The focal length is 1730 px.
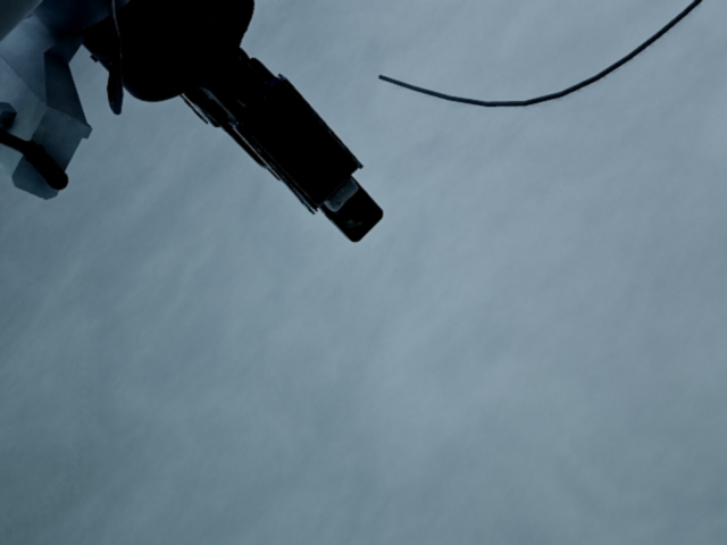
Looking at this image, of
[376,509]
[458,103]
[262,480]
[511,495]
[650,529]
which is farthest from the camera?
[458,103]

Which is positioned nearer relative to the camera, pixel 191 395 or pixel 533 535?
pixel 533 535

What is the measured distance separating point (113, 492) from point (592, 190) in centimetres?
92.7

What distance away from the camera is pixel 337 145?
791 millimetres

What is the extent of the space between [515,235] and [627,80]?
278 millimetres

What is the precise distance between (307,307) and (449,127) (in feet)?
1.18

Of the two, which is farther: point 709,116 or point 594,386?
point 709,116

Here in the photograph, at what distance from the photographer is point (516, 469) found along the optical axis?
2.13 m

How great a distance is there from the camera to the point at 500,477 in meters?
2.14

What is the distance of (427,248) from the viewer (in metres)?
2.55

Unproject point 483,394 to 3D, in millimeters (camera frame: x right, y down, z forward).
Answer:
(156, 159, 2258)

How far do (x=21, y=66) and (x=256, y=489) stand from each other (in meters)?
1.75

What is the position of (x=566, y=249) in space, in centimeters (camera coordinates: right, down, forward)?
(27.2, -3.1, 232.3)

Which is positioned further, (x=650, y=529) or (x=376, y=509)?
(x=376, y=509)

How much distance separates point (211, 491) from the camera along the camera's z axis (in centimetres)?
255.5

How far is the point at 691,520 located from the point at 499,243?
65.4 cm

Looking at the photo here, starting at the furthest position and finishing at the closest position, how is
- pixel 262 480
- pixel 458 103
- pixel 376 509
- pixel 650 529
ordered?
pixel 458 103 > pixel 262 480 > pixel 376 509 > pixel 650 529

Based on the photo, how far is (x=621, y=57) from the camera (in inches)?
98.62

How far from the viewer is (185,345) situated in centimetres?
286.6

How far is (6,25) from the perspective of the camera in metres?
0.66

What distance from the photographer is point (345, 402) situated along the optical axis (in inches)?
96.77

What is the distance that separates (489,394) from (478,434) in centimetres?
6.1

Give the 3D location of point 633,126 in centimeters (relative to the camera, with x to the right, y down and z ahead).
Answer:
(37.1, -20.1, 238.6)
